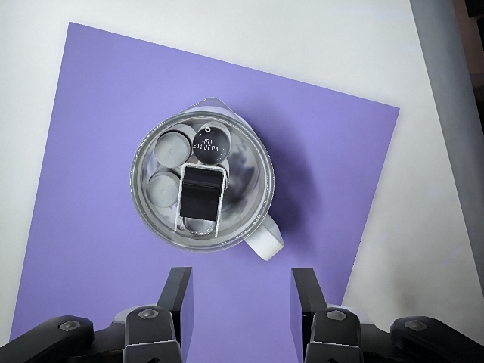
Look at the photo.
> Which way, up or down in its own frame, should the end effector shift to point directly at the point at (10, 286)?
down
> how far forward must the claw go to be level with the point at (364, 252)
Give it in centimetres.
23.7 centimetres
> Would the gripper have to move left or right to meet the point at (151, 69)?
left
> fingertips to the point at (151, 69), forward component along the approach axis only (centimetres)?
23.0 centimetres
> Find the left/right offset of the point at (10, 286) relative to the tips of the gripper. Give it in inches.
left 7.5 inches
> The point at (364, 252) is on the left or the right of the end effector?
right
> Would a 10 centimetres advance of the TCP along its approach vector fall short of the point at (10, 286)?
yes
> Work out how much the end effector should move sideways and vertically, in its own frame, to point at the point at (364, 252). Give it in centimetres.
right 10.1 centimetres and down 6.3 centimetres
